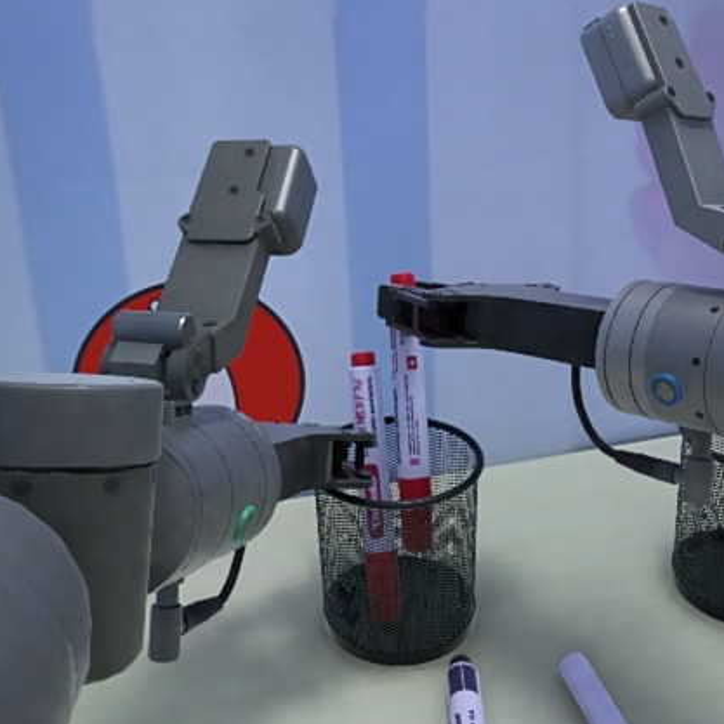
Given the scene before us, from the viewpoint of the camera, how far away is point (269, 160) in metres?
0.38

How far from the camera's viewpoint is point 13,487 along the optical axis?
9.35 inches

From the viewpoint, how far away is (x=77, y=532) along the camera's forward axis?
0.24 metres

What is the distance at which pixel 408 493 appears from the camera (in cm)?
50.5

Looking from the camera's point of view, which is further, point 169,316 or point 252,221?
point 252,221

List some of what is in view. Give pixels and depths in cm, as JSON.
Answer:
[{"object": "black mesh pen holder", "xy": [342, 627], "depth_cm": 51.1}, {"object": "white marker", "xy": [414, 427], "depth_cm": 50.4}]

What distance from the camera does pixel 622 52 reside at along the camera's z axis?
37.6 cm

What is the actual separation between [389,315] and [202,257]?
0.16 m

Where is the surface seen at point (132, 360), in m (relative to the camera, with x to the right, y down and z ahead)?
(-0.074, -0.001, 0.311)

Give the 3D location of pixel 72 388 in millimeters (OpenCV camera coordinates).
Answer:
(-72, 6, 240)

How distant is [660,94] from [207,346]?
0.20 meters

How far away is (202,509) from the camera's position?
0.30 m

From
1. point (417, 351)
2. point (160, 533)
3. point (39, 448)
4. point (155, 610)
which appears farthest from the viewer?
point (417, 351)

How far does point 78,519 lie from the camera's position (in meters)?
0.24

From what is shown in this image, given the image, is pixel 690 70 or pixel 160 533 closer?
pixel 160 533

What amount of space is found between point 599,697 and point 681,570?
115 mm

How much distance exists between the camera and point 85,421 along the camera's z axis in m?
0.24

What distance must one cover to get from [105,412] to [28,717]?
0.10m
